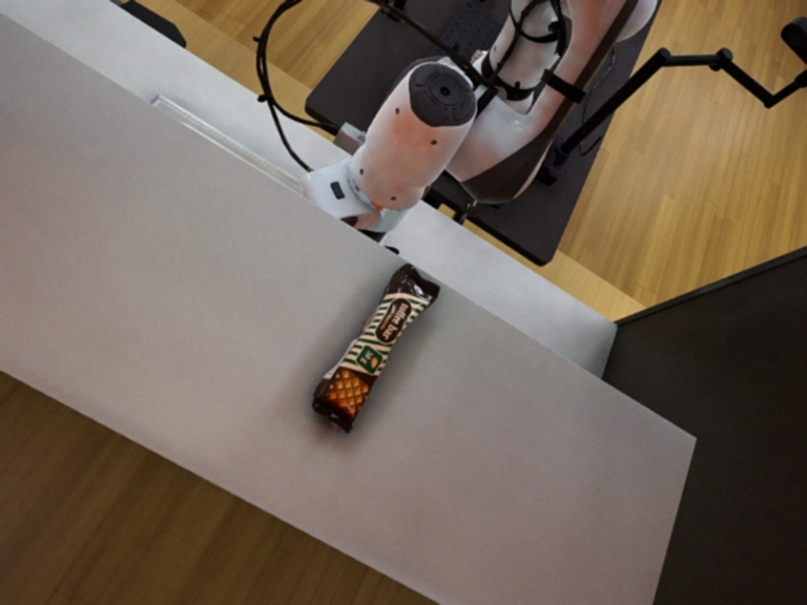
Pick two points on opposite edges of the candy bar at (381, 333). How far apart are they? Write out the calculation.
Real span ~ 12.5 cm
Opposite edges: (327, 418), (420, 275)
Span in pixels = sqrt((420 - 327)**2 + (418 - 275)**2) = 171 px
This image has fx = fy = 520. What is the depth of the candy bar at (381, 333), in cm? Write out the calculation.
Depth = focal length * real span / span in pixels = 520 * 12.5 / 171 = 38.0 cm
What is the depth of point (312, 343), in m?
0.380
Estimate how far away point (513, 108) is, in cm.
102.2
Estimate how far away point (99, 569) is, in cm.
140.8
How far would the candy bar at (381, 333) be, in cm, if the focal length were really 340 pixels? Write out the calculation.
Depth = focal length * real span / span in pixels = 340 * 12.5 / 171 = 24.9 cm
